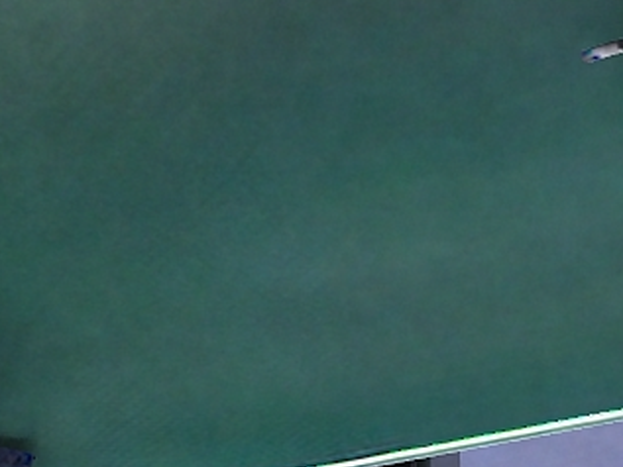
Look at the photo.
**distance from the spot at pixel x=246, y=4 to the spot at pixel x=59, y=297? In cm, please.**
9.4 cm.

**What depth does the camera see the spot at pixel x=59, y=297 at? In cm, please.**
28.3 cm.

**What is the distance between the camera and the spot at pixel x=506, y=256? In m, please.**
0.266 m.

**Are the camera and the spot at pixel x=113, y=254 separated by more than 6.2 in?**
Yes.

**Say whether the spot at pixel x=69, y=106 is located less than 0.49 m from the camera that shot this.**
Yes.

